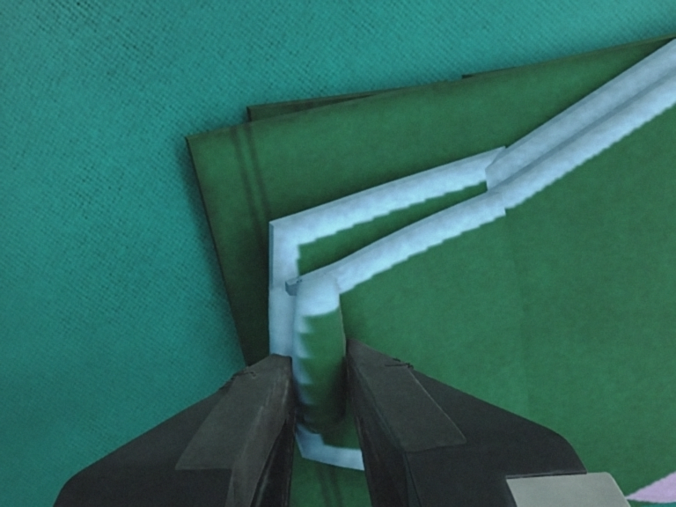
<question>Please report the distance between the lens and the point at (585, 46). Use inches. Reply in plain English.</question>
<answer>The point at (585, 46) sits 7.0 inches from the camera.</answer>
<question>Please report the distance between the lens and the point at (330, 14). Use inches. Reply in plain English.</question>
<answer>The point at (330, 14) sits 6.8 inches from the camera.</answer>
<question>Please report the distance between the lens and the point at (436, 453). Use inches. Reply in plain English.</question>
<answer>The point at (436, 453) sits 3.3 inches from the camera.</answer>
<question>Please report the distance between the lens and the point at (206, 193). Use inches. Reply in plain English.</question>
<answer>The point at (206, 193) sits 6.8 inches from the camera.</answer>
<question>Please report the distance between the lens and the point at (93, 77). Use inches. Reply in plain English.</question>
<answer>The point at (93, 77) sits 6.8 inches from the camera.</answer>
